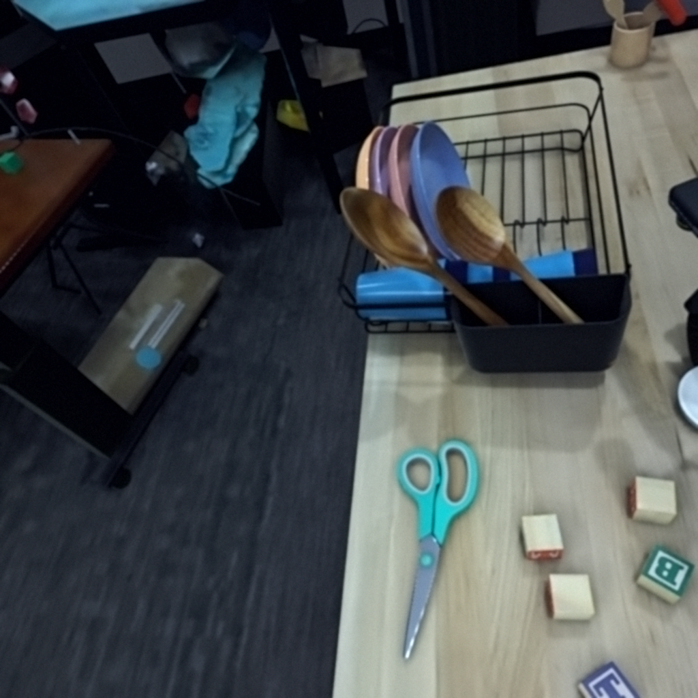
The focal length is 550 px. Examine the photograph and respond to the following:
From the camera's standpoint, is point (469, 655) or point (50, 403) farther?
point (50, 403)

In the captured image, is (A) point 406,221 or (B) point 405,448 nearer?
(A) point 406,221

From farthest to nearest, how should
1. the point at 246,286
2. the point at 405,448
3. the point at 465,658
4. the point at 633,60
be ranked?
the point at 246,286 > the point at 633,60 > the point at 405,448 > the point at 465,658

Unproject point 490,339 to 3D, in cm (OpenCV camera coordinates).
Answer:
(13.2, -0.9, 51.1)

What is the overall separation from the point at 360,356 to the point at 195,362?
57.1cm

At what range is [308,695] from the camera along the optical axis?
1.224 meters

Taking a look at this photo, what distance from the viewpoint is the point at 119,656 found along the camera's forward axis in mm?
1377

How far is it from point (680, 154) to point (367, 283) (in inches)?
18.75

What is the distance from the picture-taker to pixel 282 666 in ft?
4.173

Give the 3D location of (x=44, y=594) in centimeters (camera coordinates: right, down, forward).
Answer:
(-85.2, 68.6, 152.7)

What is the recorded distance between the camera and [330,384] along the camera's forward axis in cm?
170.1

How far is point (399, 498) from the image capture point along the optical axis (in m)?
0.553

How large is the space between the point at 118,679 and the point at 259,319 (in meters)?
1.125

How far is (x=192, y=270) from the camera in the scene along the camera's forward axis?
2.047 m

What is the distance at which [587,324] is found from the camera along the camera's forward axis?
466 millimetres

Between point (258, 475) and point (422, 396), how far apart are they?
3.508 feet

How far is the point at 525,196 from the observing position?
0.758 metres
